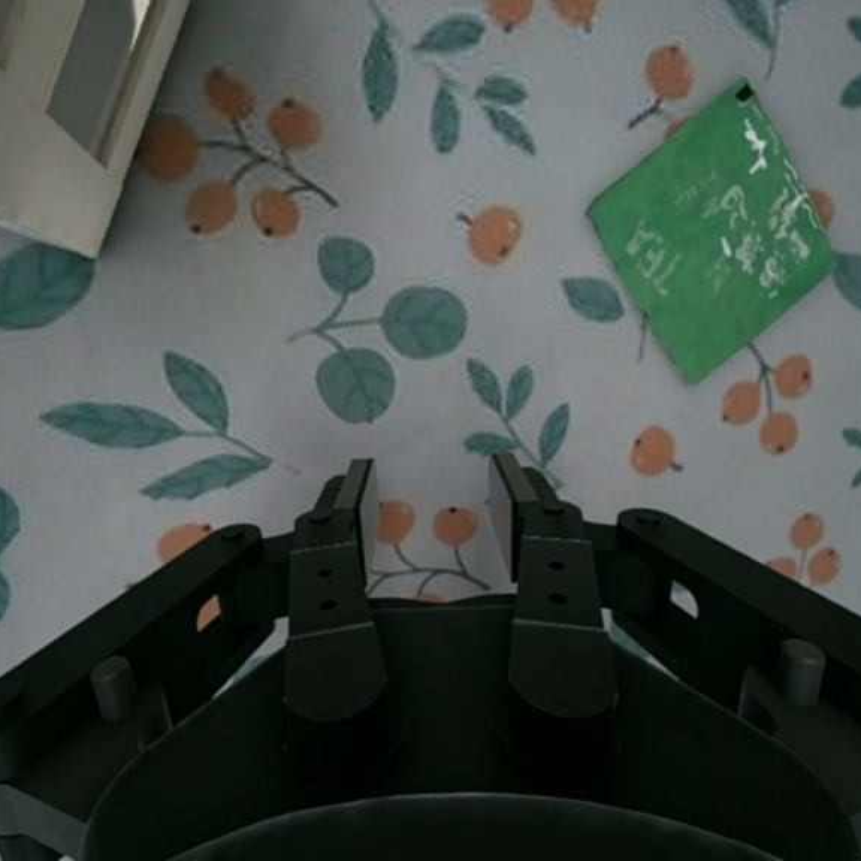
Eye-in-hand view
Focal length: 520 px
- Estimate the green tea bag packet's real width, not how big it looks in the image.
- I'd put it at 9.2 cm.
- Estimate the camera's range to the green tea bag packet.
- Around 22.5 cm.
